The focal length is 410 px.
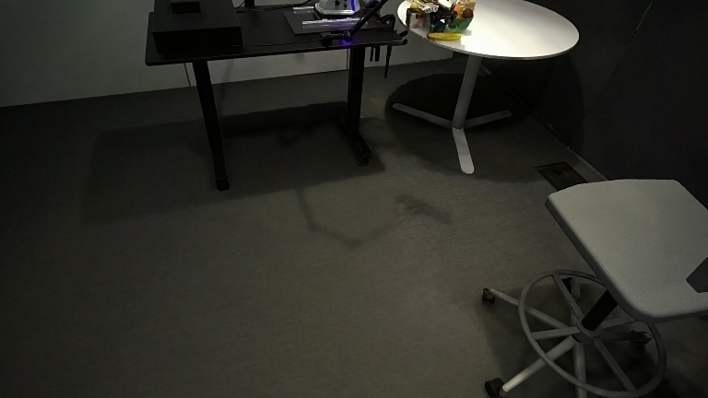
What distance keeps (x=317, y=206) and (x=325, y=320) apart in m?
0.675

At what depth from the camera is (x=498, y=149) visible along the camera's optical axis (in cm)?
264.7

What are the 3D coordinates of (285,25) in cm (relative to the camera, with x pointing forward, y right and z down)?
(201.1, -33.8, -85.4)

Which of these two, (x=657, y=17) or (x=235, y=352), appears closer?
(x=235, y=352)

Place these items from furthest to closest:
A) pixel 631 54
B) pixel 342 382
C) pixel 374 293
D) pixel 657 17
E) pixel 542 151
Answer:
pixel 542 151
pixel 631 54
pixel 657 17
pixel 374 293
pixel 342 382

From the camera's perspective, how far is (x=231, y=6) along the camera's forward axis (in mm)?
1902

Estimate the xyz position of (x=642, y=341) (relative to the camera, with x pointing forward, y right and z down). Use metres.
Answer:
(1.631, 1.149, 0.568)

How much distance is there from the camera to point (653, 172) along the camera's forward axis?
2.167 m

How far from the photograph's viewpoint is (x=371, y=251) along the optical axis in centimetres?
197.9

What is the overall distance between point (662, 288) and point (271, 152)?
2.036m

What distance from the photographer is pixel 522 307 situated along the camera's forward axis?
1499 millimetres

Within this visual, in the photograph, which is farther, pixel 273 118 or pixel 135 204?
pixel 273 118

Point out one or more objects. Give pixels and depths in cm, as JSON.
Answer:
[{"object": "swivel chair", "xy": [651, 231], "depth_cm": 114.3}]

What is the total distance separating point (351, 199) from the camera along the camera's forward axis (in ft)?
7.356

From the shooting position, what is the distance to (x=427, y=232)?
208.9 centimetres

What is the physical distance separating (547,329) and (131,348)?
1675mm

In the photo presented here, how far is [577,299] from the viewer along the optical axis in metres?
1.669

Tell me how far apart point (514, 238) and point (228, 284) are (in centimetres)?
141.7
